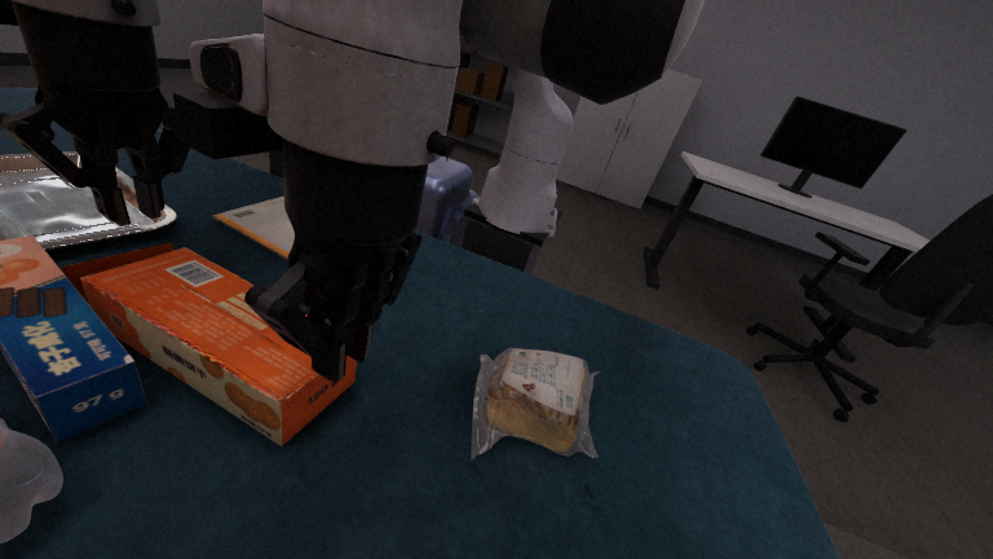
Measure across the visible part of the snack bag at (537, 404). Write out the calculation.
True size ≈ 11.2 cm
Edge pixels: (473, 404), (589, 404)
Apparent size = 589 - 473 = 116 px
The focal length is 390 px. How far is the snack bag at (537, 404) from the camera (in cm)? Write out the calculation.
Depth = focal length · true size / apparent size = 390 · 11.2 / 116 = 37.7 cm
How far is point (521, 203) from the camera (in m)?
0.744
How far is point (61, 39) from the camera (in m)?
0.276
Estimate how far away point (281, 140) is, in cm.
23.1
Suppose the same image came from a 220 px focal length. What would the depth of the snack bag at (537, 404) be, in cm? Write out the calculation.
Depth = focal length · true size / apparent size = 220 · 11.2 / 116 = 21.2 cm
